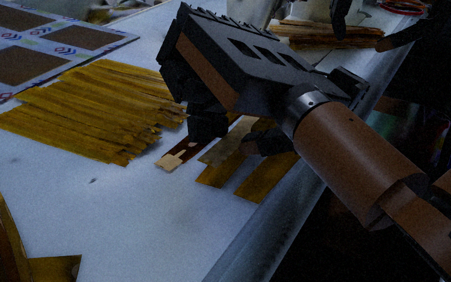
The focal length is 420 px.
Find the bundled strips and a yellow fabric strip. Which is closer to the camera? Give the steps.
Bundled strips: pixel (296, 32), depth ~ 88.8 cm
Yellow fabric strip: pixel (269, 178), depth ~ 49.3 cm
Comparison: 49.3 < 88.8
Answer: yellow fabric strip
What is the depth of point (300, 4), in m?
0.96
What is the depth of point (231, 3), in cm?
67.7
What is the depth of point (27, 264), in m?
0.38
